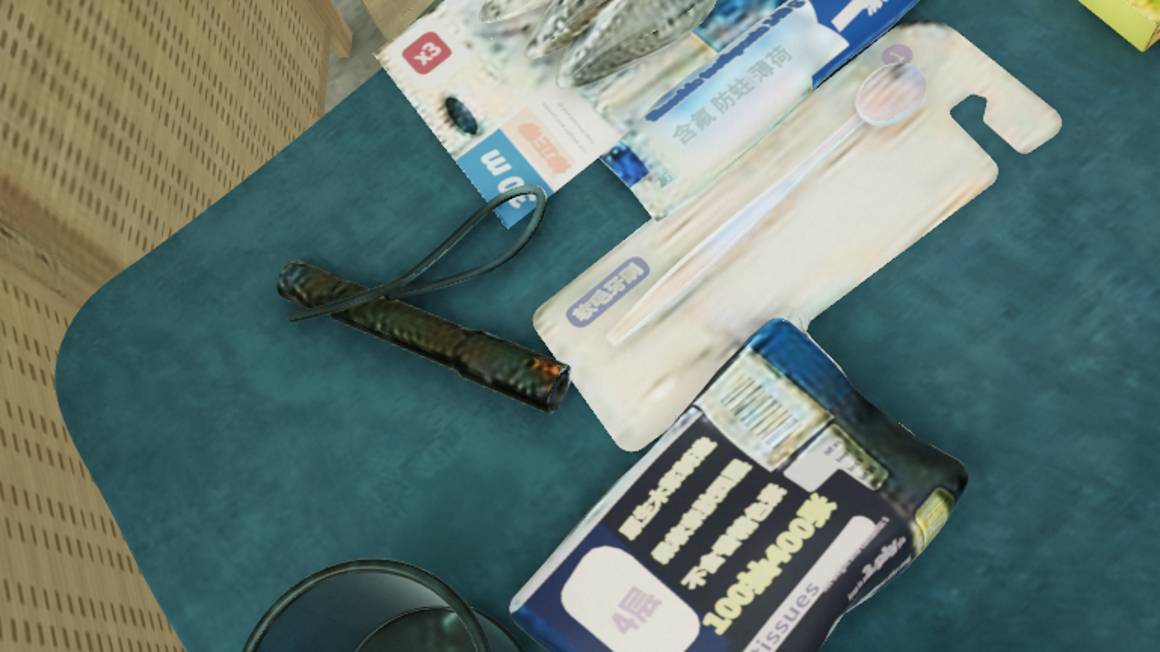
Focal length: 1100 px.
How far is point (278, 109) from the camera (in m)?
1.29
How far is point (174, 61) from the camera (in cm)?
105.3
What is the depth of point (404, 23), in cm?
145.9
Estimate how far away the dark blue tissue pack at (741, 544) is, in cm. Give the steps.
Real span: about 9.2 cm
Endpoints: (648, 451), (830, 633)
Apparent span = sqrt((830 - 648)^2 + (633 - 451)^2) = 257 px
Depth = focal length * real span / apparent span = 1100 * 9.2 / 257 = 39.4 cm
